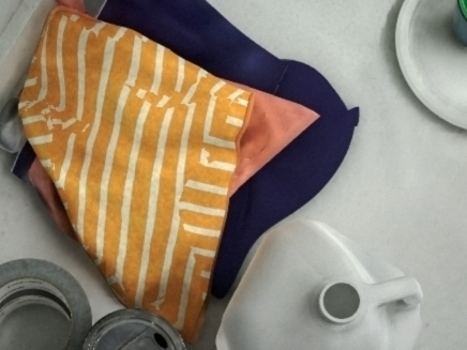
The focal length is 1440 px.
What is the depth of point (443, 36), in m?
1.406
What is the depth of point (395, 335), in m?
1.187
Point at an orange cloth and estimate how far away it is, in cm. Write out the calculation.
Location: (174, 131)
Edge pixels: (94, 263), (164, 47)
Span in the image = √((164 − 94)² + (263 − 47)²) = 227 px
Actual span ≈ 20.8 cm
Depth = focal length × actual span / span in the image = 1440 × 20.8 / 227 = 131.9 cm
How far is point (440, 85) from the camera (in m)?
1.392
